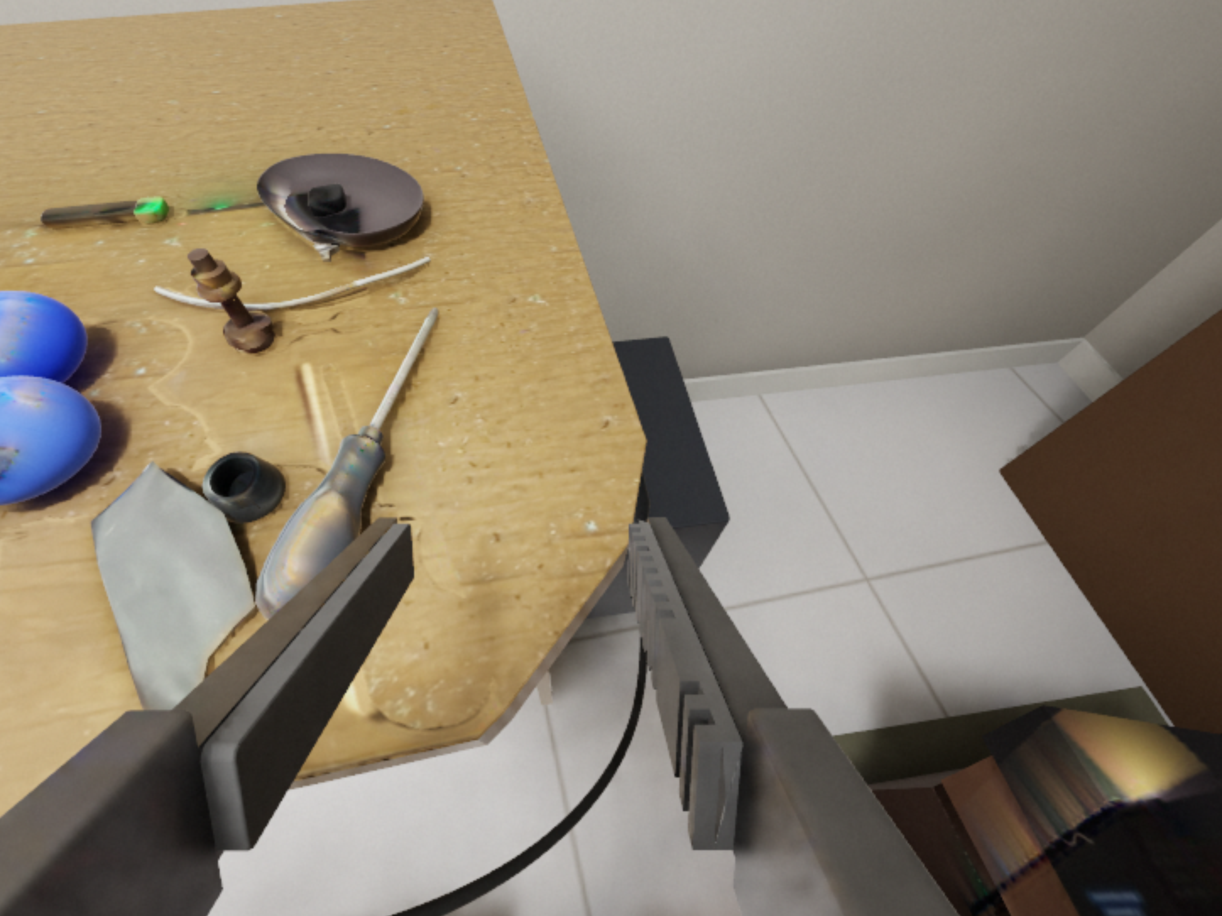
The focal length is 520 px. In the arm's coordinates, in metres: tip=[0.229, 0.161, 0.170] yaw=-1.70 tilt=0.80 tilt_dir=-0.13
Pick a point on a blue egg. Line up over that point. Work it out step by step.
Blue egg: at (5, 419)
Where the gripper would land: (538, 636)
Error right in the image ≈ -0.169 m
Error up in the image ≈ 0.059 m
Image right, in the arm's axes = (cos(yaw), sin(yaw)) = (cos(-1.70), sin(-1.70)) = (-0.129, -0.992)
Image up, in the arm's axes = (-sin(yaw), cos(yaw)) = (0.992, -0.129)
Move = error right × image right + error up × image up = -0.169 × (-0.129, -0.992) + 0.059 × (0.992, -0.129) = (0.080, 0.160) m
New position = tip + move = (0.229, 0.161) + (0.080, 0.160) = (0.309, 0.321) m
Distance to move = √(0.080² + 0.160²) = 0.179 m
Already lined up (within 0.02 m)? 0.179 ≥ 0.02, so no
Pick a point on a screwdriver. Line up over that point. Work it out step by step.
Screwdriver: at (291, 572)
Where the gripper would land: (538, 636)
Error right in the image ≈ -0.069 m
Error up in the image ≈ 0.012 m
Image right, in the arm's axes = (cos(yaw), sin(yaw)) = (cos(-1.70), sin(-1.70)) = (-0.129, -0.992)
Image up, in the arm's axes = (-sin(yaw), cos(yaw)) = (0.992, -0.129)
Move = error right × image right + error up × image up = -0.069 × (-0.129, -0.992) + 0.012 × (0.992, -0.129) = (0.021, 0.067) m
New position = tip + move = (0.229, 0.161) + (0.021, 0.067) = (0.250, 0.228) m
Distance to move = √(0.021² + 0.067²) = 0.070 m
Already lined up (within 0.02 m)? 0.070 ≥ 0.02, so no
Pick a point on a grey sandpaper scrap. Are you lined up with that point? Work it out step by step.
Grey sandpaper scrap: at (186, 592)
Where the gripper would land: (538, 636)
Error right in the image ≈ -0.109 m
Error up in the image ≈ 0.012 m
Image right, in the arm's axes = (cos(yaw), sin(yaw)) = (cos(-1.70), sin(-1.70)) = (-0.129, -0.992)
Image up, in the arm's axes = (-sin(yaw), cos(yaw)) = (0.992, -0.129)
Move = error right × image right + error up × image up = -0.109 × (-0.129, -0.992) + 0.012 × (0.992, -0.129) = (0.026, 0.107) m
New position = tip + move = (0.229, 0.161) + (0.026, 0.107) = (0.255, 0.268) m
Distance to move = √(0.026² + 0.107²) = 0.110 m
Lined up (within 0.02 m)? 0.110 ≥ 0.02, so no
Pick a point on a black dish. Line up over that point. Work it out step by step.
Black dish: at (376, 183)
Where the gripper would land: (538, 636)
Error right in the image ≈ -0.097 m
Error up in the image ≈ 0.244 m
Image right, in the arm's axes = (cos(yaw), sin(yaw)) = (cos(-1.70), sin(-1.70)) = (-0.129, -0.992)
Image up, in the arm's axes = (-sin(yaw), cos(yaw)) = (0.992, -0.129)
Move = error right × image right + error up × image up = -0.097 × (-0.129, -0.992) + 0.244 × (0.992, -0.129) = (0.255, 0.065) m
New position = tip + move = (0.229, 0.161) + (0.255, 0.065) = (0.484, 0.226) m
Distance to move = √(0.255² + 0.065²) = 0.263 m
Already lined up (within 0.02 m)? 0.263 ≥ 0.02, so no
